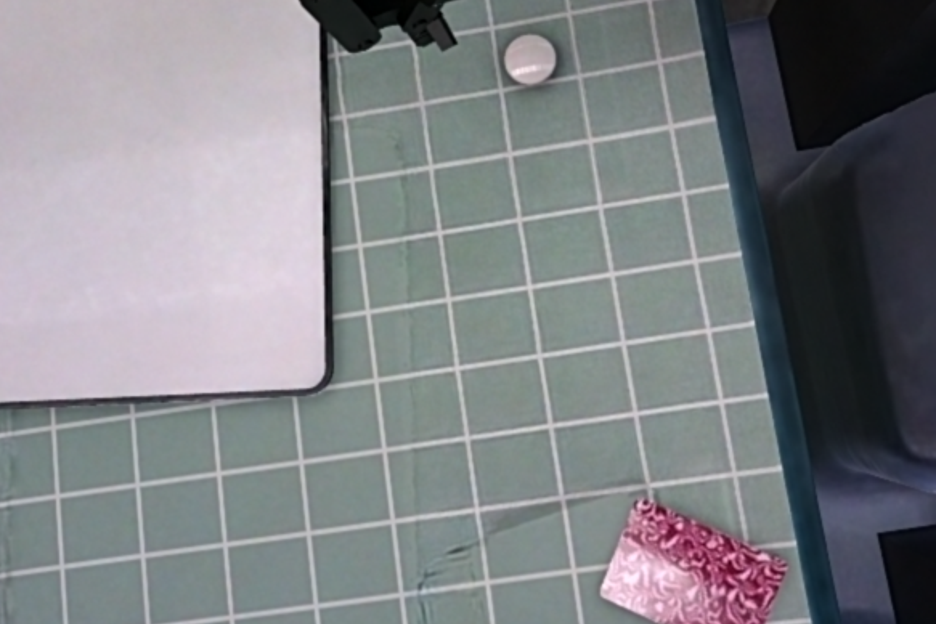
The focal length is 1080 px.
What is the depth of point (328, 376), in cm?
60.0
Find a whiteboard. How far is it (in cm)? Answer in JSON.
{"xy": [135, 85], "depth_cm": 64.0}
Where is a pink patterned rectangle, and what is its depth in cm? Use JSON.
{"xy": [723, 607], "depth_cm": 56.6}
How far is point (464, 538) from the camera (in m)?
0.583
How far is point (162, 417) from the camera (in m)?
0.607
